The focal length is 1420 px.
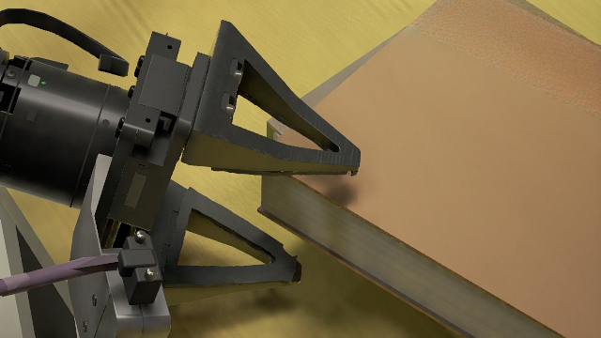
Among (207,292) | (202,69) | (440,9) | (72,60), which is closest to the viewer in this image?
(202,69)

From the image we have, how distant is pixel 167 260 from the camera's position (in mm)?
653

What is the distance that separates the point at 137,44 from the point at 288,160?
240 millimetres

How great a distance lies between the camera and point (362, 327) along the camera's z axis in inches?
26.46

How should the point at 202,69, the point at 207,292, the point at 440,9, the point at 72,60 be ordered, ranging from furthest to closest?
the point at 72,60, the point at 440,9, the point at 207,292, the point at 202,69

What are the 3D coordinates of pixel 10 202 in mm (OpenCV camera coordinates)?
(-149, 17, 730)

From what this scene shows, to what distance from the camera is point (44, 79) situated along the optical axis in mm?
606

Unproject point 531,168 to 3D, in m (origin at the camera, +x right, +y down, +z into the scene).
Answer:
(0.104, 0.000, 0.637)

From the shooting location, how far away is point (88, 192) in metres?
0.59

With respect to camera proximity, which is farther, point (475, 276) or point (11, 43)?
point (11, 43)

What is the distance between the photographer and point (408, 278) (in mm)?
622

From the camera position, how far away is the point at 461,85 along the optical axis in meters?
0.67

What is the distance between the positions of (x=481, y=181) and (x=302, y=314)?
0.11m

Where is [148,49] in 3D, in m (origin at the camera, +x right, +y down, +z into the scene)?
(-0.065, -0.051, 0.604)

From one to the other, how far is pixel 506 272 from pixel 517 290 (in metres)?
0.01

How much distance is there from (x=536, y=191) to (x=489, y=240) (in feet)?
0.12

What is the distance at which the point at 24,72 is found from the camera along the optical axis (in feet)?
1.99

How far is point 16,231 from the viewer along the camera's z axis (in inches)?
47.13

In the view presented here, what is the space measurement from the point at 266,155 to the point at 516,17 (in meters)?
0.19

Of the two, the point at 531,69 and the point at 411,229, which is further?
the point at 531,69

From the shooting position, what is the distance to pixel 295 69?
79.4 cm

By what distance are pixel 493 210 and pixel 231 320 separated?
13.9 centimetres
